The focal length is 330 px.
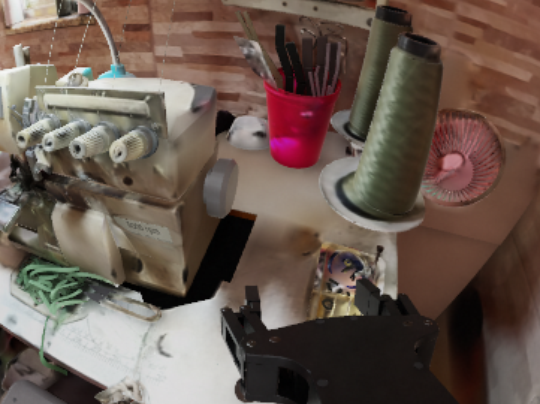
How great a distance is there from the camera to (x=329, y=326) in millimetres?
134

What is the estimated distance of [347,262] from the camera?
1.321 feet

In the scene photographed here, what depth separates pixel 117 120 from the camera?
0.793 ft

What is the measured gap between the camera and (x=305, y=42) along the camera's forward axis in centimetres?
44.7

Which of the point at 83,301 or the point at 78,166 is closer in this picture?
the point at 78,166

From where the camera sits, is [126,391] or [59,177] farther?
[59,177]

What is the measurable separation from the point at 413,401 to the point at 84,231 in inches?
12.34

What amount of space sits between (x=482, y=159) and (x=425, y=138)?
0.795ft

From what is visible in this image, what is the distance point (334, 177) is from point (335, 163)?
0.022 metres

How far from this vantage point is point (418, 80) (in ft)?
0.794

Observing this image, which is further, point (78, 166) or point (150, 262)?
point (150, 262)

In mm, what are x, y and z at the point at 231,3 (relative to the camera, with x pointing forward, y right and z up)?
(439, -52, 302)

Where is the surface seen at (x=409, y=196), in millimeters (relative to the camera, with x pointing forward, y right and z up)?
(308, 138, 5)

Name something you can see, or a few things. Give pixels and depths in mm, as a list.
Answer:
- large olive thread cone (385, 156): 294 mm
- cream overlock sewing machine (141, 211): 284 mm

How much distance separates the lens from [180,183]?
27.3 cm

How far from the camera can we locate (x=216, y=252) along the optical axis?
0.416 metres

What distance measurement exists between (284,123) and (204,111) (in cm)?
22.9

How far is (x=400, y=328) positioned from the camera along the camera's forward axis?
0.129 meters
